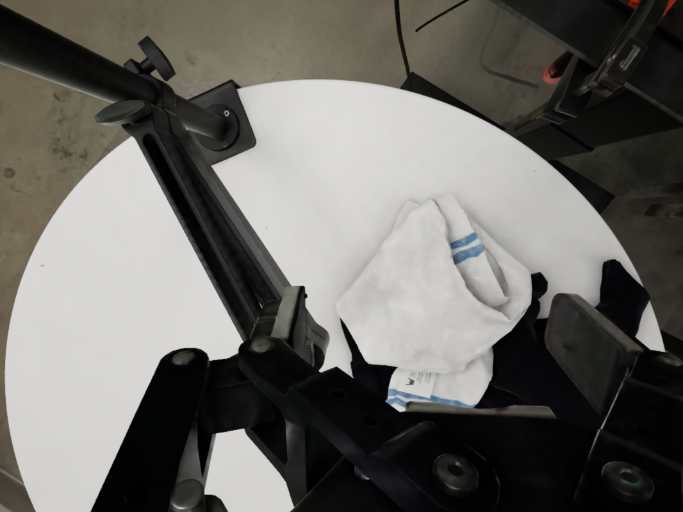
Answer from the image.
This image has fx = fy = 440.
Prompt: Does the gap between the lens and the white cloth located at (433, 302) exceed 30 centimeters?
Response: Yes.

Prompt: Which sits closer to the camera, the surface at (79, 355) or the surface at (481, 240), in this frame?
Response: The surface at (481, 240).

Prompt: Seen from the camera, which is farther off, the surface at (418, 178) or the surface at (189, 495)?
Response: The surface at (418, 178).

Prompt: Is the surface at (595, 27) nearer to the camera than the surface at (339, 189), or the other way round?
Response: The surface at (595, 27).

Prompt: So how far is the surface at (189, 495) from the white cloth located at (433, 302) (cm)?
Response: Roughly 42.9 centimeters.

